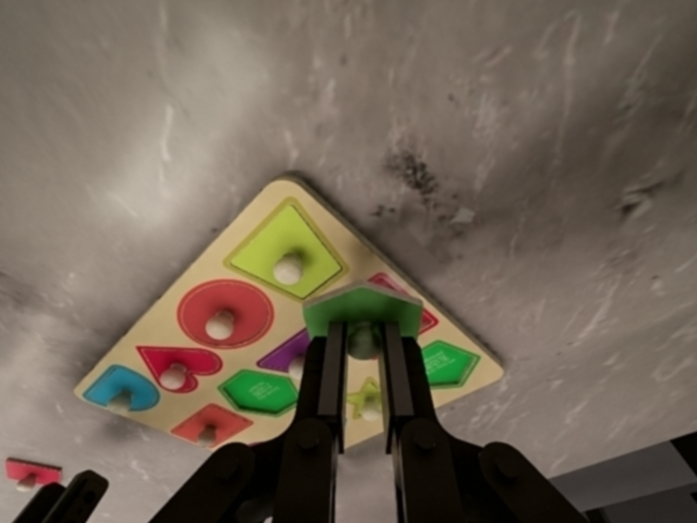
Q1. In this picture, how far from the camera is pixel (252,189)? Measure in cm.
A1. approximately 13.6 cm

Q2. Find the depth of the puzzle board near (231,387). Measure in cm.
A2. approximately 21.7 cm

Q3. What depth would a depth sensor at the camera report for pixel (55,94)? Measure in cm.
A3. approximately 11.7 cm

